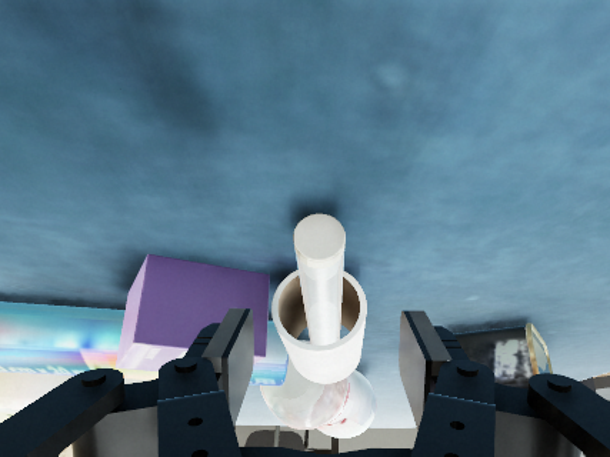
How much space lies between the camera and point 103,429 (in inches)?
4.12

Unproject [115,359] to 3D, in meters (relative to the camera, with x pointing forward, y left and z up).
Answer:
(0.312, 0.118, -0.081)

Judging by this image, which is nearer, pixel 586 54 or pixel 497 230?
pixel 586 54

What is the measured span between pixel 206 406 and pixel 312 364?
187 mm

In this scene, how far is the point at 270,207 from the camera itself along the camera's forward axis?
205mm

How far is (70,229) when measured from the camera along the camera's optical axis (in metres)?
0.23

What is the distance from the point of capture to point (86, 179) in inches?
7.43

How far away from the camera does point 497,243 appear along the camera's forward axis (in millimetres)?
230

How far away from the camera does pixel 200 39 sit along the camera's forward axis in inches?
4.96

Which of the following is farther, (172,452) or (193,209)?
(193,209)

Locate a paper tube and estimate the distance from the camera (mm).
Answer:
(289, 324), 297 mm

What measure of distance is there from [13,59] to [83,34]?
0.02 metres

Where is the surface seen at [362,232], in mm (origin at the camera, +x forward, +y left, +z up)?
(223, -26, -2)

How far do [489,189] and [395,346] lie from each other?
26.3 centimetres

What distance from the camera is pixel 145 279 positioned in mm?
243

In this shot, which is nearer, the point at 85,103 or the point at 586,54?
the point at 586,54

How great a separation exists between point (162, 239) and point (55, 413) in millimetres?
144

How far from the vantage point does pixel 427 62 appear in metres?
0.13
